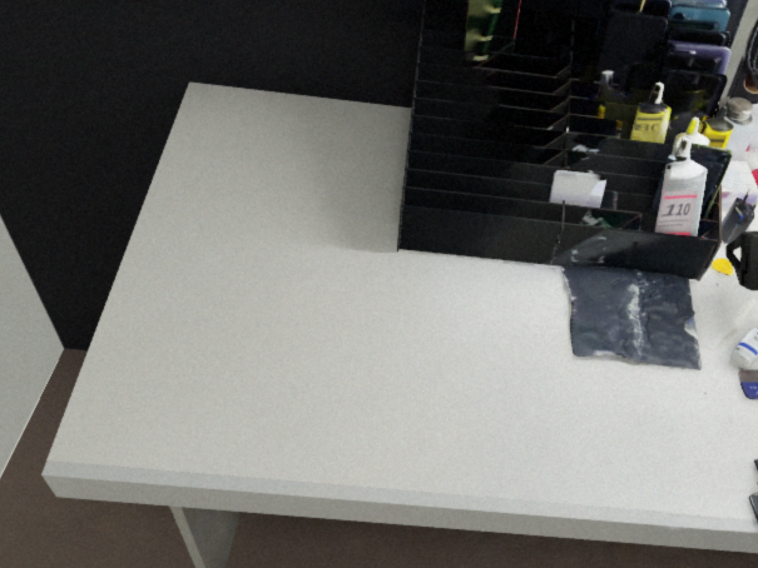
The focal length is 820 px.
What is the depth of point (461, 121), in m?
1.061
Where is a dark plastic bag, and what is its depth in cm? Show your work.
Pixel: (610, 318)
Edge pixels: (571, 308), (695, 323)
Apparent size = sqrt((695 - 571)^2 + (323 - 308)^2) = 125 px
Real size: about 16.1 cm
Depth = focal length * real size / apparent size = 820 * 16.1 / 125 = 105.6 cm
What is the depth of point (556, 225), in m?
1.037
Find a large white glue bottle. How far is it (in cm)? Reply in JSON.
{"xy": [675, 182], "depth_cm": 99.1}
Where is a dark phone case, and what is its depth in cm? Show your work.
Pixel: (618, 66)
Edge pixels: (622, 86), (639, 13)
Apparent size = sqrt((639 - 622)^2 + (86 - 13)^2) = 75 px
Real size: about 10.1 cm
Depth = focal length * real size / apparent size = 820 * 10.1 / 75 = 110.4 cm
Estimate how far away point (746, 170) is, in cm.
121.6
